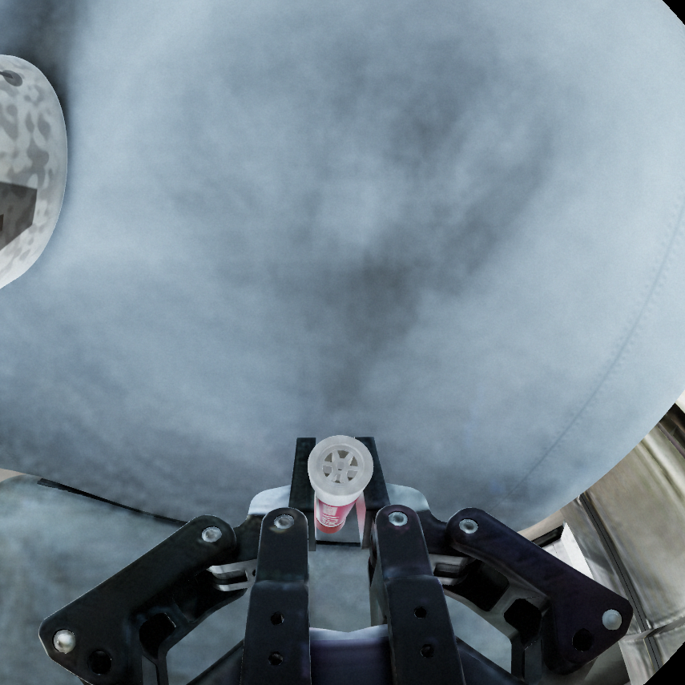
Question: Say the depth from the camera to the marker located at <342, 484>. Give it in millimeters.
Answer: 84mm

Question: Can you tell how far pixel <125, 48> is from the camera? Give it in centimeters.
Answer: 6cm

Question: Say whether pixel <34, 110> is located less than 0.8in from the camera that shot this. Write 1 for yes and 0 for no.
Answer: 0

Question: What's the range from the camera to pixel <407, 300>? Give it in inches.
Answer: 5in

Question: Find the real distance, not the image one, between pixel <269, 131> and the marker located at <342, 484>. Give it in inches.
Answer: 4in

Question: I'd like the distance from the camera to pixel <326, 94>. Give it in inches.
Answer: 3in

